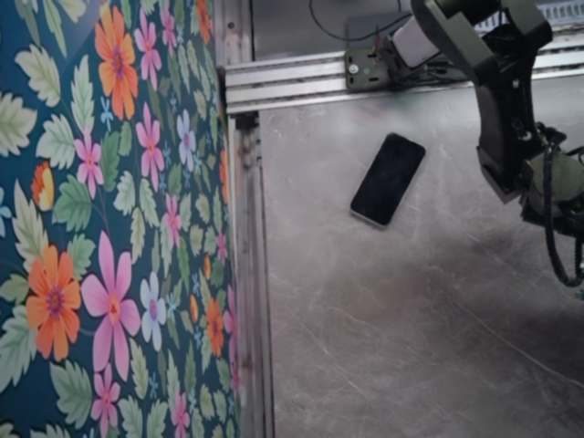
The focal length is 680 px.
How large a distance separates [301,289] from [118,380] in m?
0.47

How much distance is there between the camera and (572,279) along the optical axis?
0.79 metres

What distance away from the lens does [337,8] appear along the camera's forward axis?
1.17 metres

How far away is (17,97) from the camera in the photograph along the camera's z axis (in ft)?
1.64

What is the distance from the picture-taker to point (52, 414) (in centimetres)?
51.4

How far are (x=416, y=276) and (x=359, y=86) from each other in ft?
1.05

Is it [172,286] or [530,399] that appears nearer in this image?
[172,286]

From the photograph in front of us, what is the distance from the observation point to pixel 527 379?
1.00 meters

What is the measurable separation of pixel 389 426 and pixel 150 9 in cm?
67.5

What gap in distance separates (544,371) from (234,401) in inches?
18.64

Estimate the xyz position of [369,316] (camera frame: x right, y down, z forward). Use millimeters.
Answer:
(119, 150, 1056)

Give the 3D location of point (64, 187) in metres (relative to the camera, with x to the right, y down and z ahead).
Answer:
(-0.188, -0.026, 0.565)

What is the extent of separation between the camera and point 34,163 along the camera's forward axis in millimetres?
518

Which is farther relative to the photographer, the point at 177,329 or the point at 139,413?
the point at 177,329

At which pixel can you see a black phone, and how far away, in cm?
[407, 159], 108.9 cm

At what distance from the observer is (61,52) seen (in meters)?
0.58

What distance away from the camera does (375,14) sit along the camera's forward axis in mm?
1162
